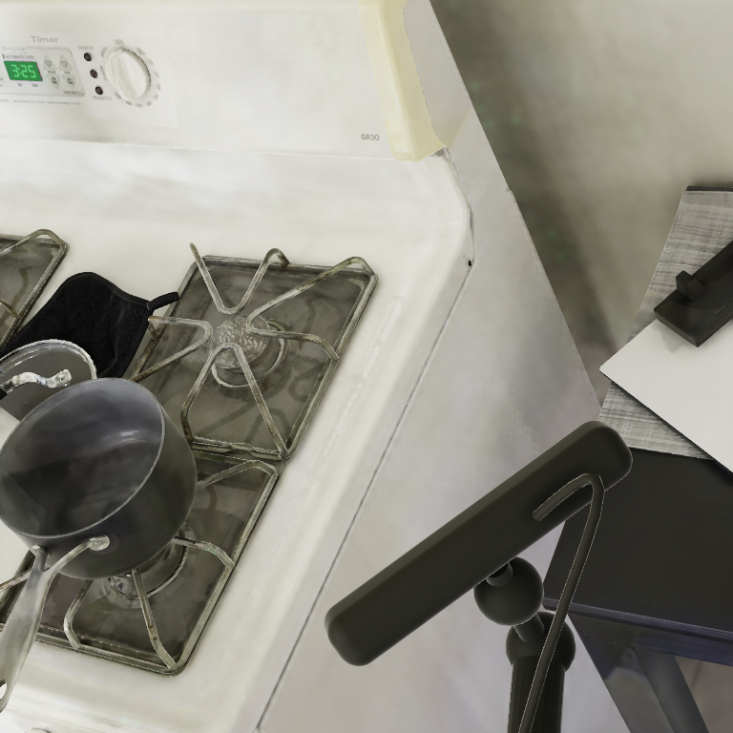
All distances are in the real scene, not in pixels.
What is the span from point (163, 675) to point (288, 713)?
0.110 metres

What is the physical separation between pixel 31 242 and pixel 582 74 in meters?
0.627

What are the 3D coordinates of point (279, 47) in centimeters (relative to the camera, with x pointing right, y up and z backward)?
(-7.8, 28.4, -142.0)

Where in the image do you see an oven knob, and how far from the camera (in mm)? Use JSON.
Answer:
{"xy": [127, 80], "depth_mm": 1518}

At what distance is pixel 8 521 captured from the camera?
4.457ft

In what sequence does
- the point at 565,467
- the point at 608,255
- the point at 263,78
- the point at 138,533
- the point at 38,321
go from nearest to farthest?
the point at 565,467, the point at 138,533, the point at 263,78, the point at 38,321, the point at 608,255

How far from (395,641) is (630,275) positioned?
3.847ft

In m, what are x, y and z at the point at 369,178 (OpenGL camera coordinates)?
(0.003, 0.183, -1.554)

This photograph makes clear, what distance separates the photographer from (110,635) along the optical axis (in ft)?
4.646

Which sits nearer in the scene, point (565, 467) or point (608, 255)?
point (565, 467)

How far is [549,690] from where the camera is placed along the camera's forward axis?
826 mm

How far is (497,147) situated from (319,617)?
0.649 m

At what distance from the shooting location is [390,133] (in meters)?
1.415

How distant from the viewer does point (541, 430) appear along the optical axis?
5.672 ft

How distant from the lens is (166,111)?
1533mm

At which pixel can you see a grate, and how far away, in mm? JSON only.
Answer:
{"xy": [345, 262], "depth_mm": 1517}

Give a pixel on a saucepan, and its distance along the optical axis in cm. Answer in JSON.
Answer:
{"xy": [95, 516], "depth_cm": 142.7}

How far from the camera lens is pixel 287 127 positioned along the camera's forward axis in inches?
57.89

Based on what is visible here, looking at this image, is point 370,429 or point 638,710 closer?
point 370,429

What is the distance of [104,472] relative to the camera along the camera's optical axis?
57.36 inches
